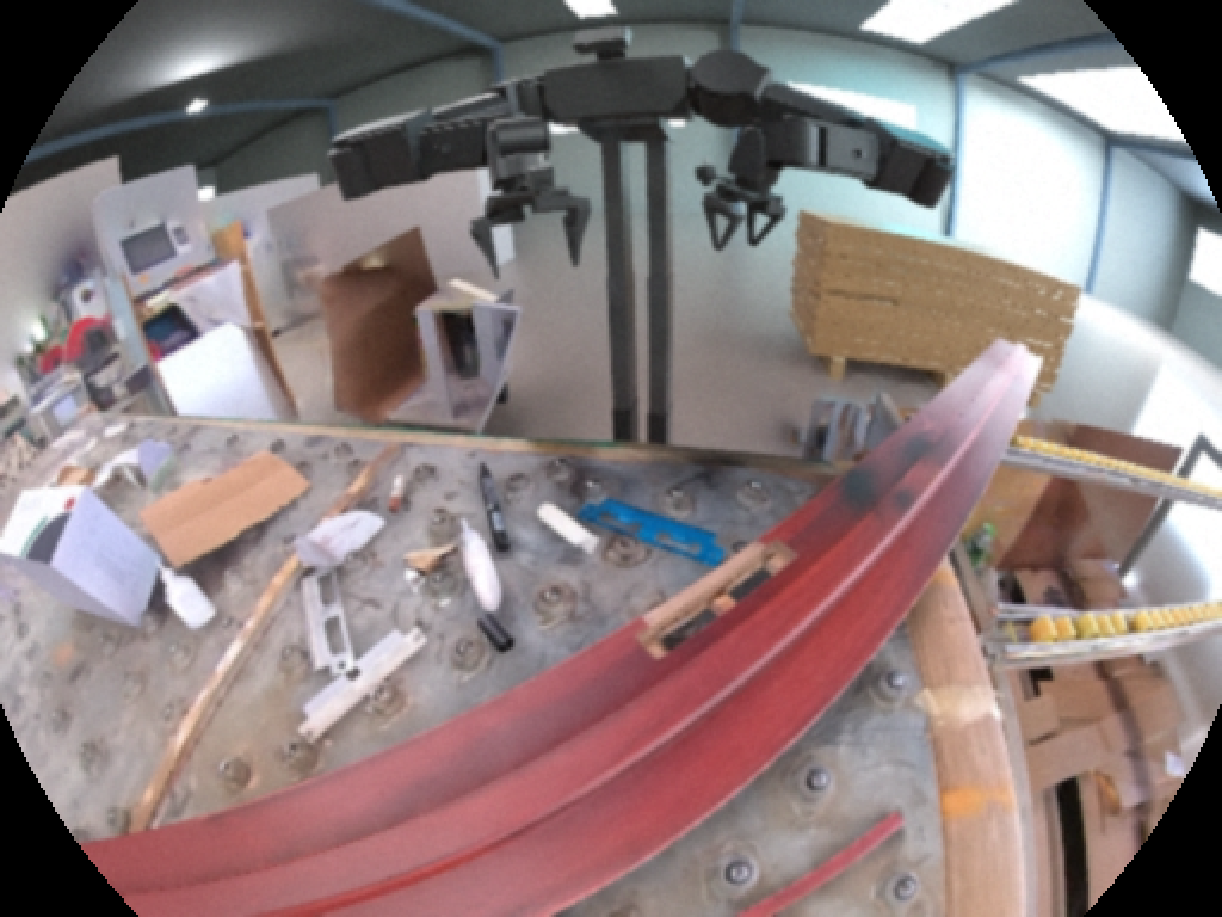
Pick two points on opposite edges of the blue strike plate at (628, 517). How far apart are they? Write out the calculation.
Physical size ≈ 14.4 cm
Opposite edges: (583, 506), (725, 553)
Size in the image = √((725 − 583)² + (553 − 506)²) = 150 px
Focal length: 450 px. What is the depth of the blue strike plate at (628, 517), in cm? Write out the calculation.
Distance from the camera = focal length × physical size / size in the image = 450 × 14.4 / 150 = 43.2 cm
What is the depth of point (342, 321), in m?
1.785
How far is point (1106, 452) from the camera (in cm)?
71.4
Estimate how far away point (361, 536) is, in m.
0.408
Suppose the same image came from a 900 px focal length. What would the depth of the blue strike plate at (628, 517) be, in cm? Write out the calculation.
Distance from the camera = focal length × physical size / size in the image = 900 × 14.4 / 150 = 86.4 cm
